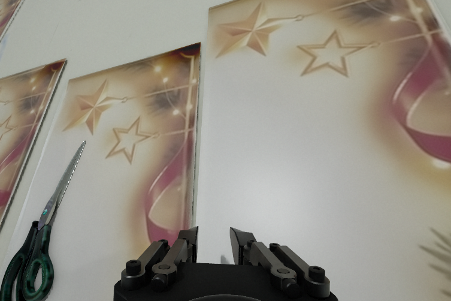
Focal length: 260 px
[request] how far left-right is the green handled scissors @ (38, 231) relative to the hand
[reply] Left: 23.0 cm.
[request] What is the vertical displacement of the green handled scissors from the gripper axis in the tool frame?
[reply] Down: 4.2 cm.
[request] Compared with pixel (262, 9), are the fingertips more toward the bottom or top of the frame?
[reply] Bottom.
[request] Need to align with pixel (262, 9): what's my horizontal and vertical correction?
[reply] Right: 8.0 cm, up: 28.3 cm.
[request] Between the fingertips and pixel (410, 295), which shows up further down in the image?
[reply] Pixel (410, 295).
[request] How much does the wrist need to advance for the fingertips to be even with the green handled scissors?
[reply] 11.9 cm.
